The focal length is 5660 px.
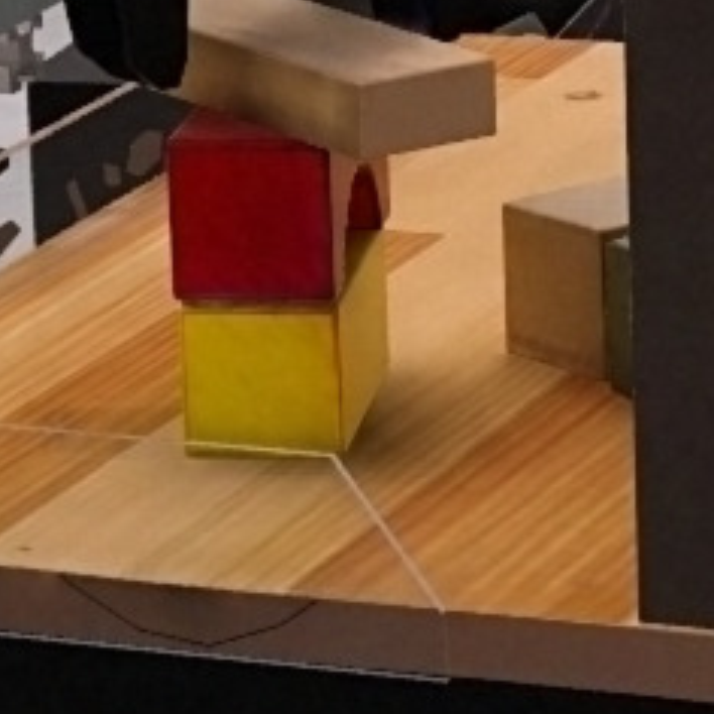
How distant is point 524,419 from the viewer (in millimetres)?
1039

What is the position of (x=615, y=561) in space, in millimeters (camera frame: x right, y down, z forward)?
(44, 35, 958)

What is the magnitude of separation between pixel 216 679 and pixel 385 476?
0.219ft

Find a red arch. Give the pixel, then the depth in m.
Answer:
(249, 198), 1.006 m

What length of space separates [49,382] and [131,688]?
0.398ft

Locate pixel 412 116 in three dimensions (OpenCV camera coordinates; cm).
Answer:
(1.0, -4.2, 98.8)

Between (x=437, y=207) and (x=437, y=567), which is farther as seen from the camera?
(x=437, y=207)

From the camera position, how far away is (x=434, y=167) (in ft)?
4.007

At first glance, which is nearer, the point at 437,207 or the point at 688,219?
the point at 688,219

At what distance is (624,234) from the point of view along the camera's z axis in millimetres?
1055

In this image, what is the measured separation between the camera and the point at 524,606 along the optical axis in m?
0.937

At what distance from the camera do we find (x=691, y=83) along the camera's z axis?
2.944ft

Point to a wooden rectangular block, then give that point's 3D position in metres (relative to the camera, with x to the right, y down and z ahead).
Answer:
(364,113), at (0.001, -0.042, 0.982)

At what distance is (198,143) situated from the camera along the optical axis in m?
1.005

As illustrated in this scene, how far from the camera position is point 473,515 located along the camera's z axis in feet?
3.231

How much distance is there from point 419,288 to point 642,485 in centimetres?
21.4

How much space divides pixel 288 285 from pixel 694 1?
0.140 m

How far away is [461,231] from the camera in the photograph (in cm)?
116.9
